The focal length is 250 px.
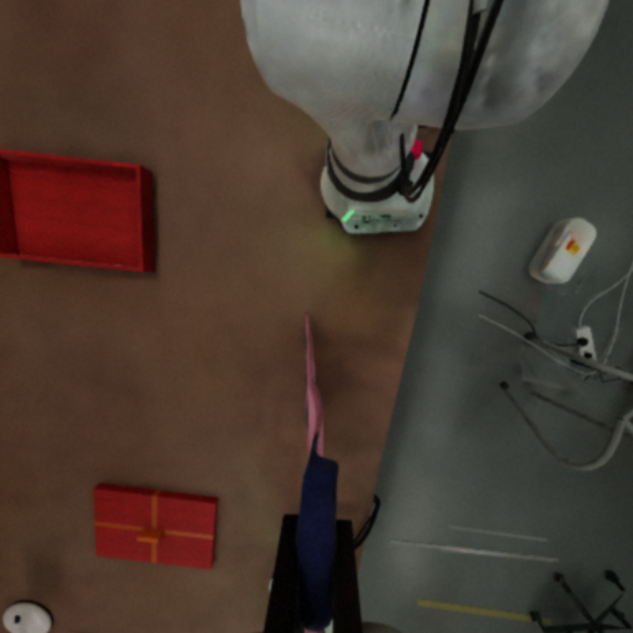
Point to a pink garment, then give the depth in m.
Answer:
(321, 474), 0.083 m

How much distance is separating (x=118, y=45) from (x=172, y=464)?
934mm

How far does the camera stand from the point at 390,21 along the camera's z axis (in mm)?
165

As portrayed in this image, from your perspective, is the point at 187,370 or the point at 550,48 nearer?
the point at 550,48

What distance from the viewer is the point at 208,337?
0.615 m

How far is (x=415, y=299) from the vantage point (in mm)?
583

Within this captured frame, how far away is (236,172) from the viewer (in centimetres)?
56.3

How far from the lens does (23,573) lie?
0.736m

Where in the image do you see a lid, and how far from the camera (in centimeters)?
[160,532], 66.4 centimeters

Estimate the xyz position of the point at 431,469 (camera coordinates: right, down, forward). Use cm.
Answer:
(67.7, 91.3, 142.1)

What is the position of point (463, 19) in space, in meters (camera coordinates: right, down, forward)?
(0.090, -0.181, 0.164)

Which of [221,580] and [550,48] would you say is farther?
[221,580]

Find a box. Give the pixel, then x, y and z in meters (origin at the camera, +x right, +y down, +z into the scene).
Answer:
(100,209), at (-0.469, -0.227, 0.581)

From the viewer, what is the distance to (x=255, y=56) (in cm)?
20.2

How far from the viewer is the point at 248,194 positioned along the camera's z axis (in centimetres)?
56.8

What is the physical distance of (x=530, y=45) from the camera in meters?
0.169

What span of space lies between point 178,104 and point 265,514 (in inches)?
39.36

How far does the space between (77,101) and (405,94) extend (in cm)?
71.2

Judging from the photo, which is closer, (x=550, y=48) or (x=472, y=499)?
(x=550, y=48)

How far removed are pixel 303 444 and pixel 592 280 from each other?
1.629 m

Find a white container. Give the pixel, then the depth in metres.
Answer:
(580, 236), 1.137 metres
